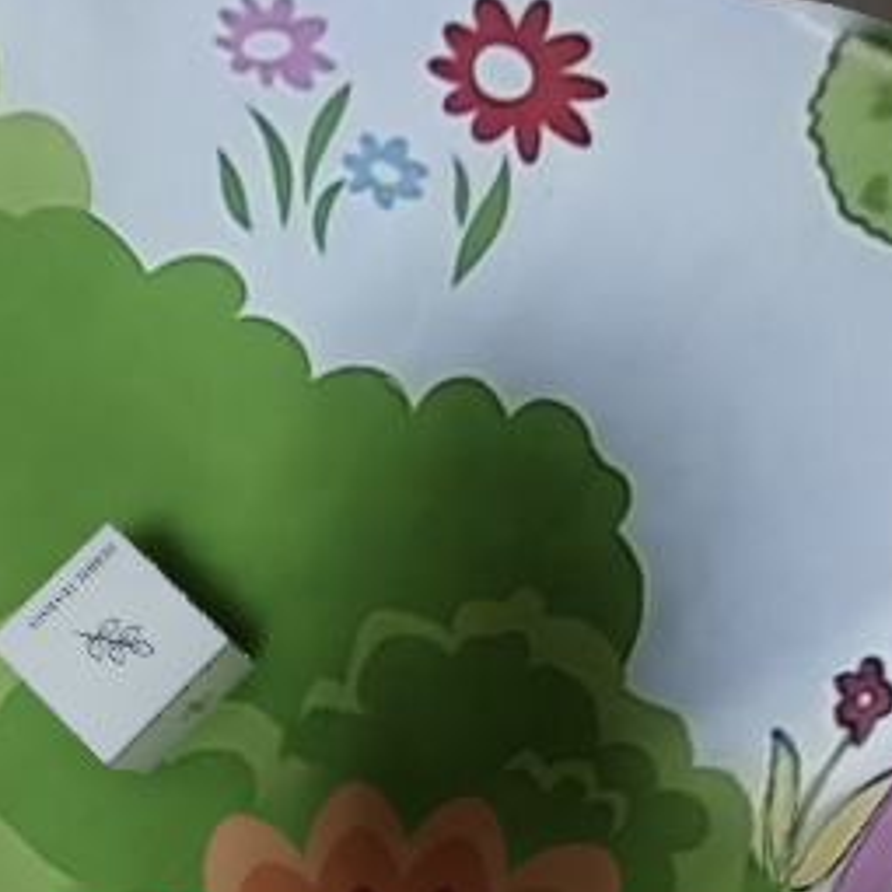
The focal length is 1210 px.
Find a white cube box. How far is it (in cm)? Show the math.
Pixel: (148, 676)
Opposite edges: (59, 714), (183, 591)
Size in the image = sqrt((183 - 59)^2 + (714 - 591)^2) = 175 px
True size ≈ 3.9 cm
Distance from the camera = focal length * true size / size in the image = 1210 * 3.9 / 175 = 27.0 cm
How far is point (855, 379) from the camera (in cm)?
29.3
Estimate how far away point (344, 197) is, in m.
0.314
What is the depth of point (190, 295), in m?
0.328
